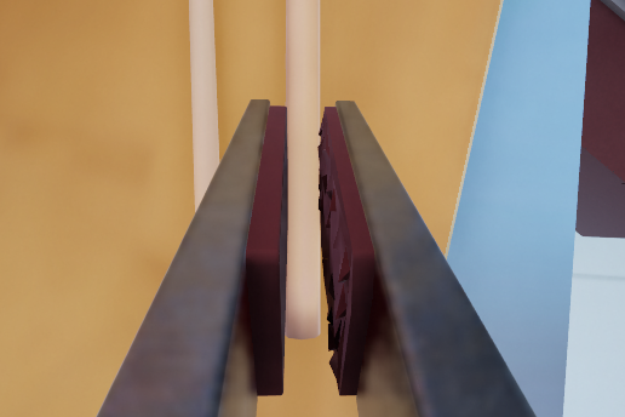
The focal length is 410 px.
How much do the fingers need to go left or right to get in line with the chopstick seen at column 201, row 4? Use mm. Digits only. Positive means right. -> -24
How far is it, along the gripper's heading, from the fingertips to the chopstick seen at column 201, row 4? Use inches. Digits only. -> 1.7
